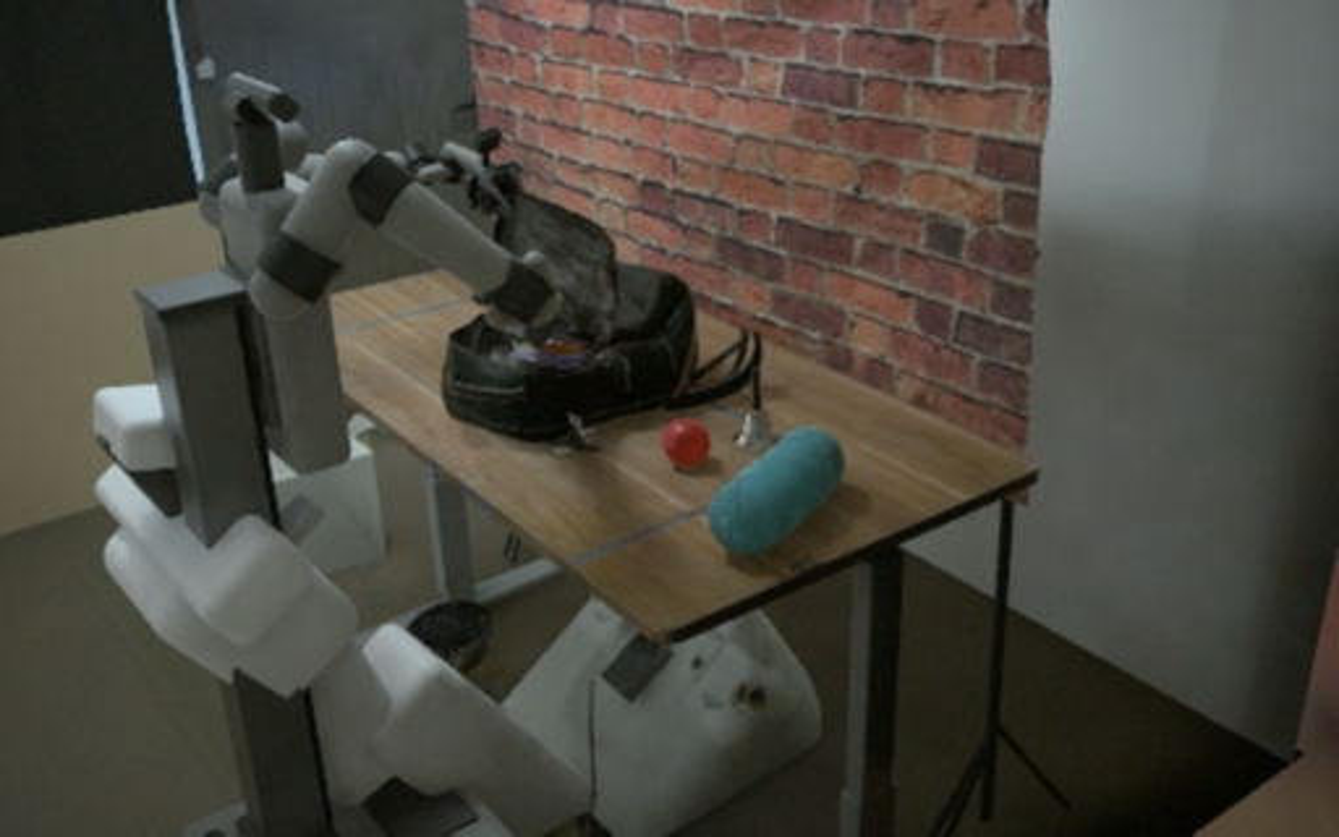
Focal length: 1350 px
will need to grip the turquoise cylinder seen at (791, 464), how wide is it
Give it in metres.
0.10 metres.
What's the z-distance of the turquoise cylinder seen at (791, 464) from the camera? Give it in metres.
1.91 metres.
